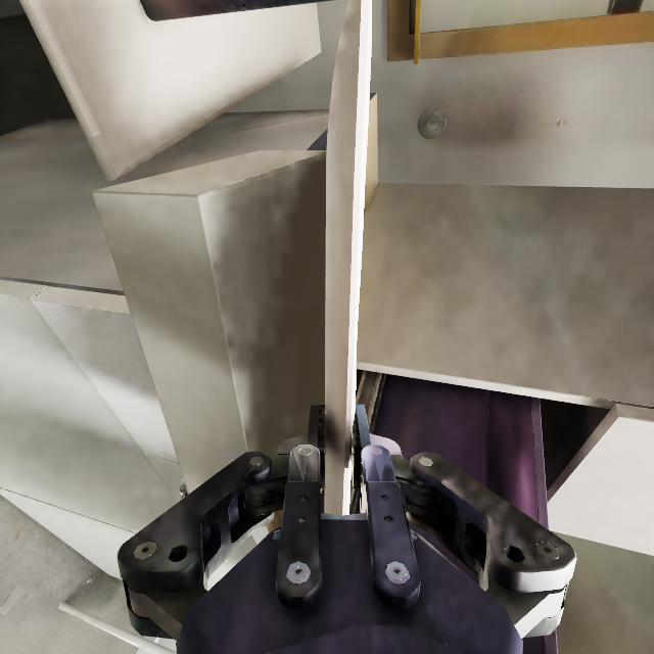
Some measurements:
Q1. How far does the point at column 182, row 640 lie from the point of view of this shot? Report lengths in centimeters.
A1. It's roughly 9.3 cm from the lens.

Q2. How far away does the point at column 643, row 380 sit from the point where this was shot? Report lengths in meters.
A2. Estimated at 0.428 m.

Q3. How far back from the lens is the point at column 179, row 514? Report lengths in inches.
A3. 4.9 in or so.

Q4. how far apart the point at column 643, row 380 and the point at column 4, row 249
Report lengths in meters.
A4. roughly 0.687 m

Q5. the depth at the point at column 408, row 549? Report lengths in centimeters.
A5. I'd say 10.7 cm.

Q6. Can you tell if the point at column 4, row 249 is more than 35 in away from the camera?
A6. no

